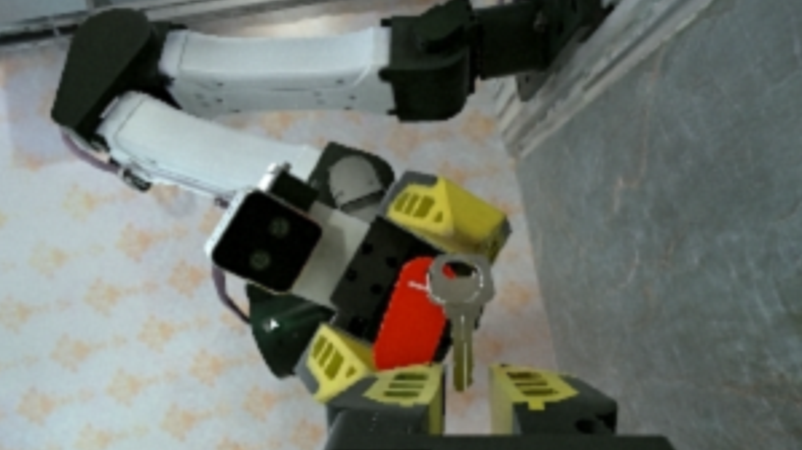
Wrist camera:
In the camera picture, the jaws need to travel toward point (797, 411) by going down.
To reach point (797, 411), the hand has to go right.
Looking through the camera, point (797, 411) is about twenty-five centimetres away.
